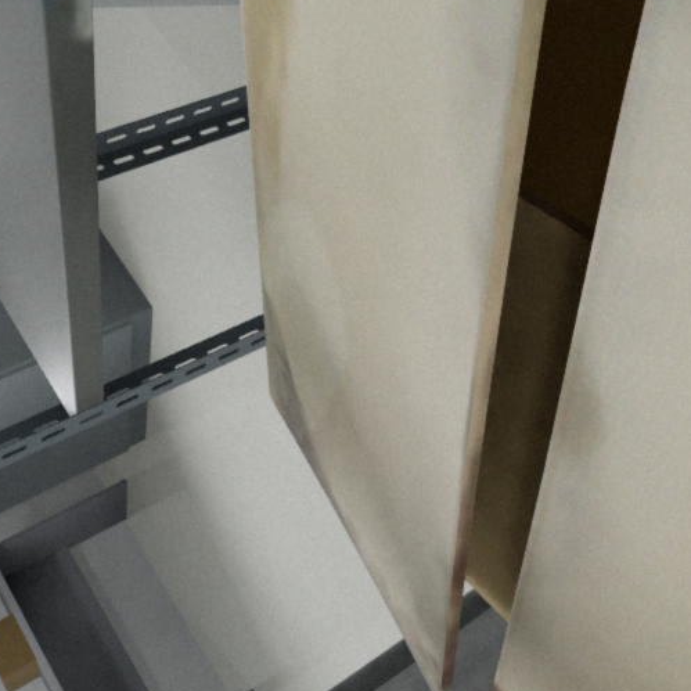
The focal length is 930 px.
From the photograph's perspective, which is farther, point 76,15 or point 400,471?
point 76,15

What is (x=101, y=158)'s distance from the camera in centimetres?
139.5

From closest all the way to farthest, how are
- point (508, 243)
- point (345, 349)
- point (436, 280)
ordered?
1. point (508, 243)
2. point (436, 280)
3. point (345, 349)

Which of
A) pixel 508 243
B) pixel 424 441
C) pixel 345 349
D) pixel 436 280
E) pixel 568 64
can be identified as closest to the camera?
pixel 508 243

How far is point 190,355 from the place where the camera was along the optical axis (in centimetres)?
124.1

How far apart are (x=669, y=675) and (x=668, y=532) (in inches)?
1.33

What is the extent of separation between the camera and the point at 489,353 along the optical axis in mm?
144

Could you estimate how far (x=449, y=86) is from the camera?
13.1cm

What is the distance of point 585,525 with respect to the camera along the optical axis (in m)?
0.165

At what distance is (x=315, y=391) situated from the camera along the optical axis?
9.65 inches

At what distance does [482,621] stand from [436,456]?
1.794ft

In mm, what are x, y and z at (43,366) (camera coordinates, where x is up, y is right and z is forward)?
(-26, -383, 1162)

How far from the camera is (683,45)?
111 millimetres

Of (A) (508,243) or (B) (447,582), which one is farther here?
(B) (447,582)

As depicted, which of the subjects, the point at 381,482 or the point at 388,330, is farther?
the point at 381,482

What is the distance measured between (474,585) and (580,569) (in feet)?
0.241

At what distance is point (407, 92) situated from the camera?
14.5 cm

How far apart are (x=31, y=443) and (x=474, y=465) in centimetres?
102.5

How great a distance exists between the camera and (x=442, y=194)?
14.2 cm

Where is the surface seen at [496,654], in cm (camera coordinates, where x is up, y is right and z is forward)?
(-21.9, 10.7, 65.4)

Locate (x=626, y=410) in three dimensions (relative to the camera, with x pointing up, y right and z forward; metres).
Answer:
(-0.010, 0.043, 0.145)

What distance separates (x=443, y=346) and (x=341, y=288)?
0.051m

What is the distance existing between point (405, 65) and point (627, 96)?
38 mm
